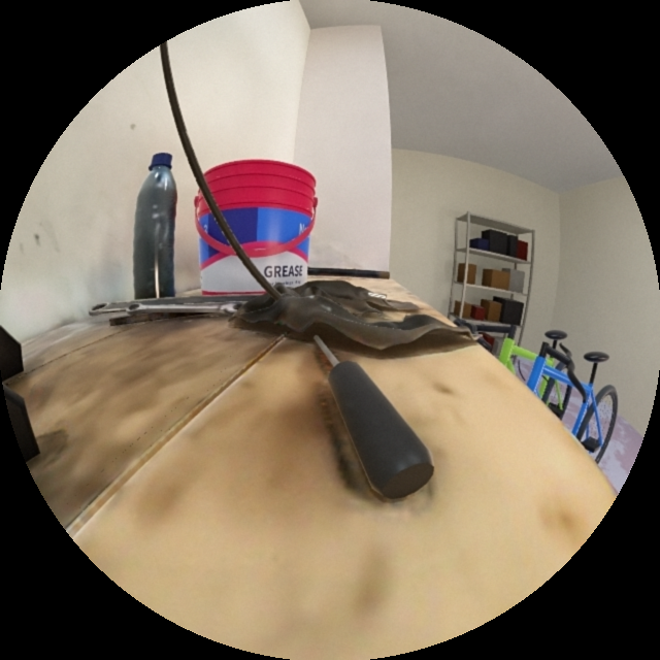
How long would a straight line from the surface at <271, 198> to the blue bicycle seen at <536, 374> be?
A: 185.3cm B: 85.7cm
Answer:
B
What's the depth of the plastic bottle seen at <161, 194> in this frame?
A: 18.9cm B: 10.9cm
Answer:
A
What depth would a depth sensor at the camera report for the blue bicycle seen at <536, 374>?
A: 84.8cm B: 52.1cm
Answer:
B
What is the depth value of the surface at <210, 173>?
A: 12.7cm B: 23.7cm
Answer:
B
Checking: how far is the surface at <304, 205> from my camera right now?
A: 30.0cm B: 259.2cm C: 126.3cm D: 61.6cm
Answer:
A
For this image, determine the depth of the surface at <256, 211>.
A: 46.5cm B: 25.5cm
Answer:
B
